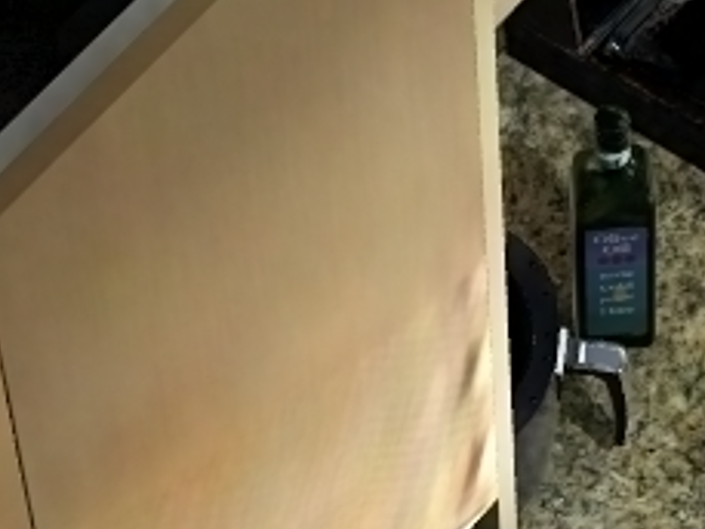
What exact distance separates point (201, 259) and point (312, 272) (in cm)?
14.7

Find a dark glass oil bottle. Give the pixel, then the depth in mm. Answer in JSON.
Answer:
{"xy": [601, 204], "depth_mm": 4367}

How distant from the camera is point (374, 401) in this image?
3.169m

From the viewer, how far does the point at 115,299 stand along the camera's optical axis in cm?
279.7

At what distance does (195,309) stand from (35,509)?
5.96 inches

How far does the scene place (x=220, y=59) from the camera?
275.3 cm

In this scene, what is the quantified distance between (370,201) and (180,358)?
0.594 ft

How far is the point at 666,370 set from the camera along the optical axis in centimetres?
453.3

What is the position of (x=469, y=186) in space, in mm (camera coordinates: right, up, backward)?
(74, 49, -3121)

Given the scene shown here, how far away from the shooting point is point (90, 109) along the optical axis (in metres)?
2.675

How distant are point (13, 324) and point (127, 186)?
10.1cm

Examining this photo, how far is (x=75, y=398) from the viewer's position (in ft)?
9.246

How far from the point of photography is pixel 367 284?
10.071ft

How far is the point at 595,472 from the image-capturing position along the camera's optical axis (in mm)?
4472

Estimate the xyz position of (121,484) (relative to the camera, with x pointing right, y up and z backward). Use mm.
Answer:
(-136, -130, -2925)
